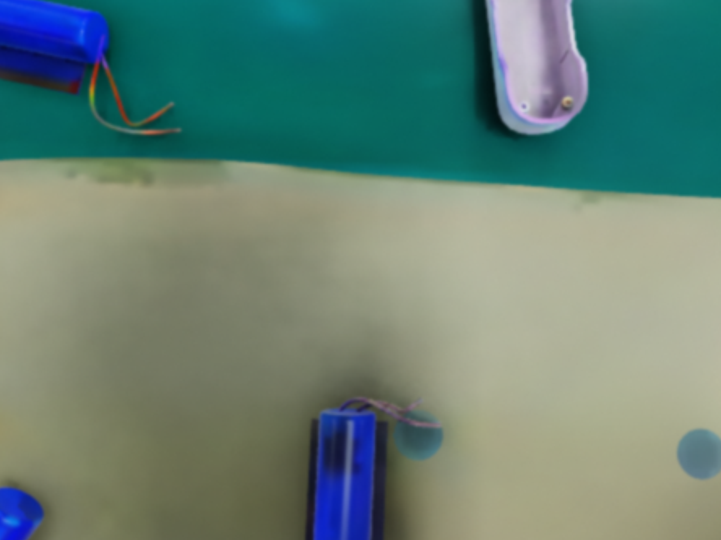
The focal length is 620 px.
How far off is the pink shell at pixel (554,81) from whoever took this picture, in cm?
~22.7 cm.
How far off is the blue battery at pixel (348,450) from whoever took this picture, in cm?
~19.7 cm.
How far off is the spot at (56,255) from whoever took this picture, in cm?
~22.8 cm.
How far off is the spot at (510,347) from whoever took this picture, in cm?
~21.4 cm.
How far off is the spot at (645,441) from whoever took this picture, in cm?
~20.9 cm.
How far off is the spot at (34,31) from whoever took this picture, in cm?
~22.7 cm.
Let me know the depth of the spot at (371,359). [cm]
~21.7 cm.
